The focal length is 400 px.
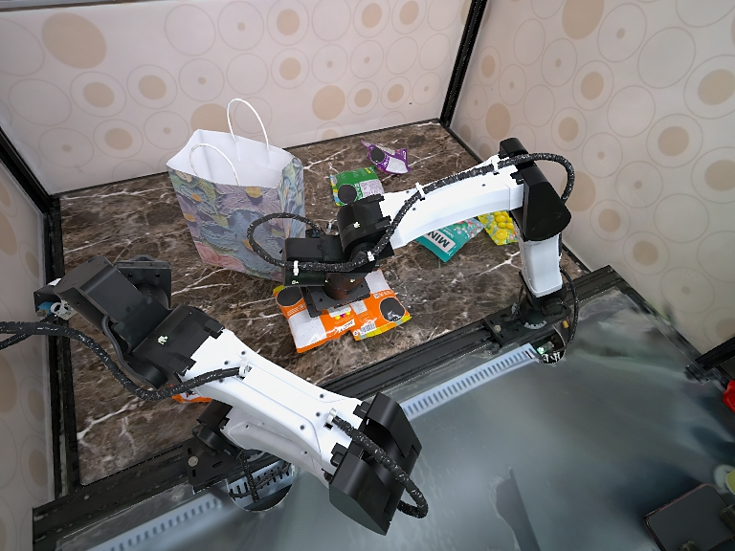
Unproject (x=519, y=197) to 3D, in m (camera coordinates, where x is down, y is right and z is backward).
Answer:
(-0.099, 0.193, -0.508)

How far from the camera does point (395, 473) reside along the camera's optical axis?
34.2cm

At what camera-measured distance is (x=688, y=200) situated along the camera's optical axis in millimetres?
808

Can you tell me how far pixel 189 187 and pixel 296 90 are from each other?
1.788 feet

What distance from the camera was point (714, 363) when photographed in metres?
0.828

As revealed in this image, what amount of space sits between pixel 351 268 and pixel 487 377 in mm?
431

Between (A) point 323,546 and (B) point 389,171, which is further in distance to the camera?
(B) point 389,171

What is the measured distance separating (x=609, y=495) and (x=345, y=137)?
1.090m

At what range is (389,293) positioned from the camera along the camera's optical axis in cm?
85.1

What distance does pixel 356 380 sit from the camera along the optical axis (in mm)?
772

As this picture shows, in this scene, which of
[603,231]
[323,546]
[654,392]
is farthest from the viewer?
[603,231]

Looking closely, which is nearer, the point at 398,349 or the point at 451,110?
the point at 398,349

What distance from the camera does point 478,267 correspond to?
0.966 meters

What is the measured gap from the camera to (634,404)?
784mm

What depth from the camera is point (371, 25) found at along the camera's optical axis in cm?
105.2

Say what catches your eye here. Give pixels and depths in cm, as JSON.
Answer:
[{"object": "paper bag", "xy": [223, 170], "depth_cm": 81.7}, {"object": "flat dark slab", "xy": [693, 521], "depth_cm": 65.7}, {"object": "purple snack bag", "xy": [391, 157], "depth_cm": 112.8}]

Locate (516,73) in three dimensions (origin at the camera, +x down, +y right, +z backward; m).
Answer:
(-0.555, 0.408, -1.094)

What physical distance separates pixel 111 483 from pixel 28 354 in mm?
299
